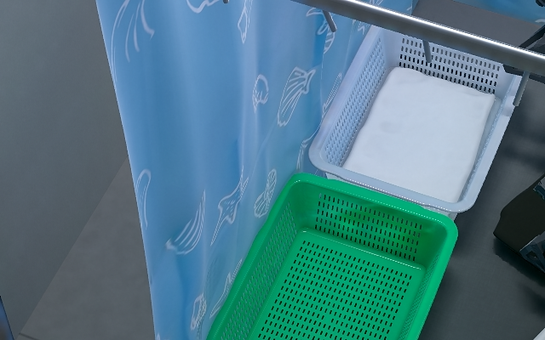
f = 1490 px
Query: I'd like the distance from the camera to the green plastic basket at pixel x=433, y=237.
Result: 7.3 feet
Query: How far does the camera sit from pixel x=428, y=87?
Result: 8.0 feet
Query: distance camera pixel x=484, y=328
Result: 7.2 feet
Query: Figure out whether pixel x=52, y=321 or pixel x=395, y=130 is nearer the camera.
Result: pixel x=395, y=130
